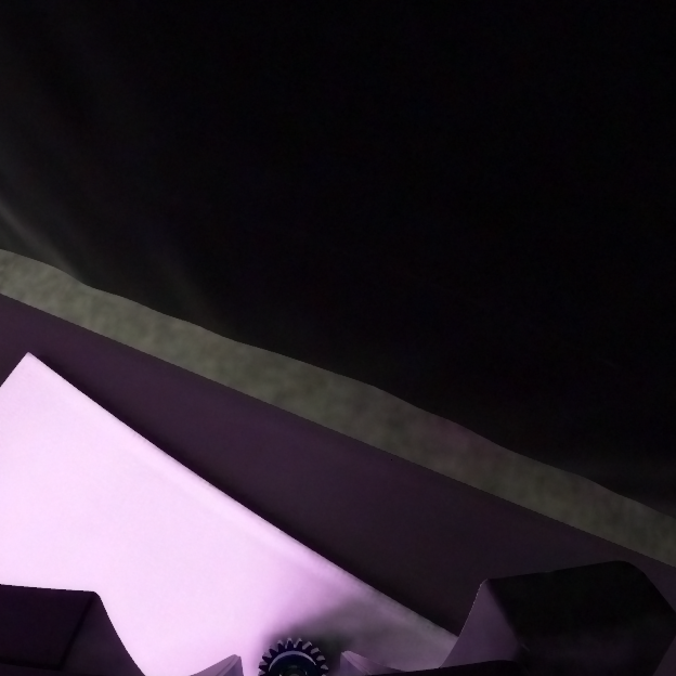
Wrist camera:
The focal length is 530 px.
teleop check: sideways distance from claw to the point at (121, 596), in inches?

2.2 in left

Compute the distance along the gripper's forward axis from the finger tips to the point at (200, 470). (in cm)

6.1 cm

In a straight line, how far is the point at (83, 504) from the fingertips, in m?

0.091 m

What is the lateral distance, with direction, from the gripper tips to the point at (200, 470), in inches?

1.2 in left

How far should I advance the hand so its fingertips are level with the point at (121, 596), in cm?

2.5 cm

